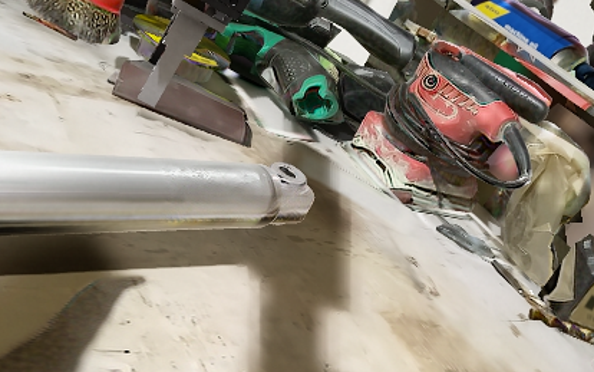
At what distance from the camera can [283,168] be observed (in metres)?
0.448

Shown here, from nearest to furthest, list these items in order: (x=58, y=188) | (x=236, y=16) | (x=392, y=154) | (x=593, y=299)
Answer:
(x=58, y=188)
(x=236, y=16)
(x=593, y=299)
(x=392, y=154)

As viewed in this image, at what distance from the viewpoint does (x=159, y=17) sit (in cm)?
70.2

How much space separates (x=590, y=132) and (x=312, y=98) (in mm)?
257

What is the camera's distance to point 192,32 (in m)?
0.516

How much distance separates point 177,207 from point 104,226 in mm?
38

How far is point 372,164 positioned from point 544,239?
167 mm

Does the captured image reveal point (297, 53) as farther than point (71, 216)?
Yes

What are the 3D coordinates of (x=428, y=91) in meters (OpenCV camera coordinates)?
(0.116, -0.083, 0.651)

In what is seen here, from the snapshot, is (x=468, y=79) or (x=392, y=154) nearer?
(x=468, y=79)

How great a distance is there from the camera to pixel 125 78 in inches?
22.32

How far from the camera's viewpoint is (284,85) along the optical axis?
698 mm

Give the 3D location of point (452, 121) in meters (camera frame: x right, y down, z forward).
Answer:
(0.134, -0.056, 0.638)

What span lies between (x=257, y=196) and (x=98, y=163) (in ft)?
0.310

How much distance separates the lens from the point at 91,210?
0.342 metres

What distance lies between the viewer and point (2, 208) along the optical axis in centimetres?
31.3

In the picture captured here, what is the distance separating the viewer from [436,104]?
2.117 feet
